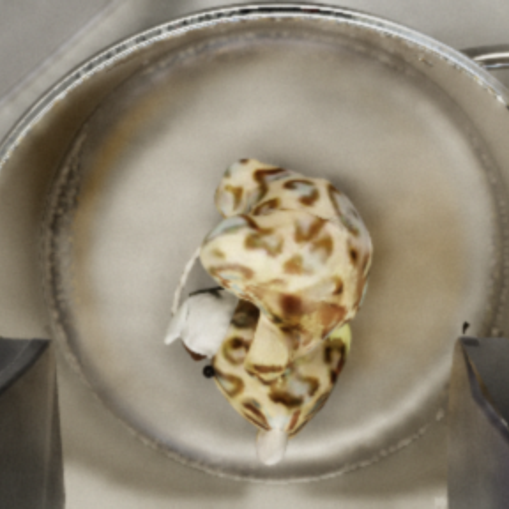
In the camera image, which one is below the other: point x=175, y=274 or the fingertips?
the fingertips
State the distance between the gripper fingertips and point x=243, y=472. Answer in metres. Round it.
approximately 0.16 m
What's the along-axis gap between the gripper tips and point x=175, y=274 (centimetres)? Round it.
approximately 14 cm
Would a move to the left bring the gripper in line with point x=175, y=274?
yes
